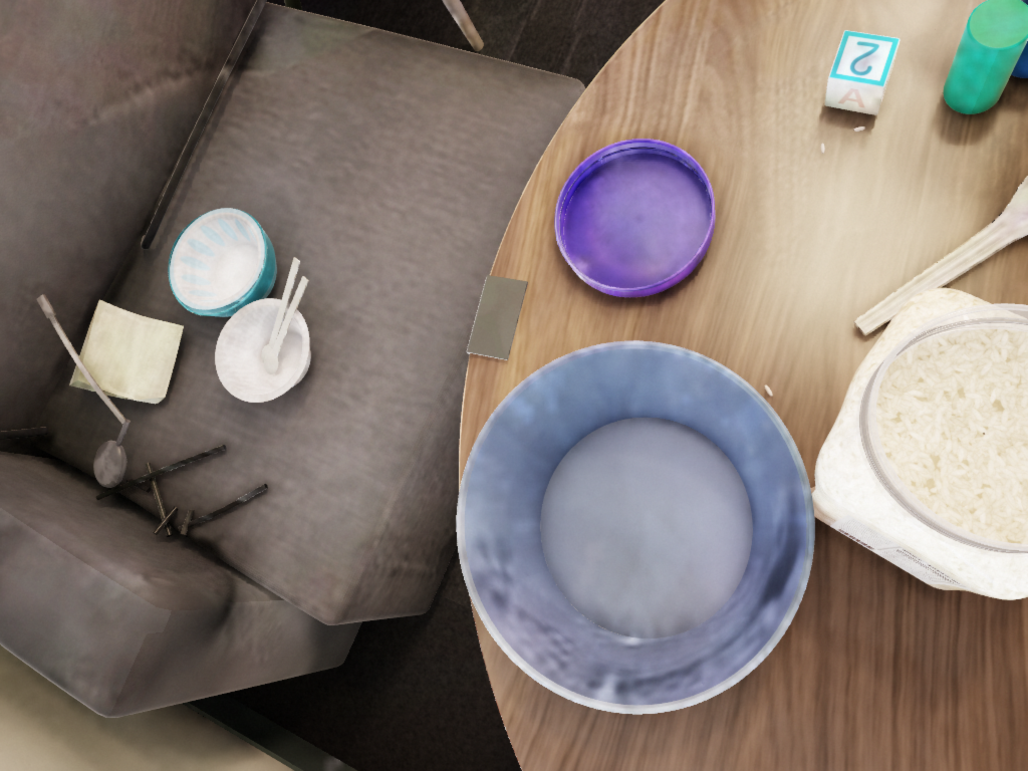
Planning a pinch grasp on the purple lid: how wide is it? Report lengths in meters.
0.094
Quick check: width of the blue bowl at (685, 471)? Report lengths in meters.
0.174
Check whether the toy alphabet block at (866, 76) measures more than 0.01 m from side to side. Yes or no?
yes
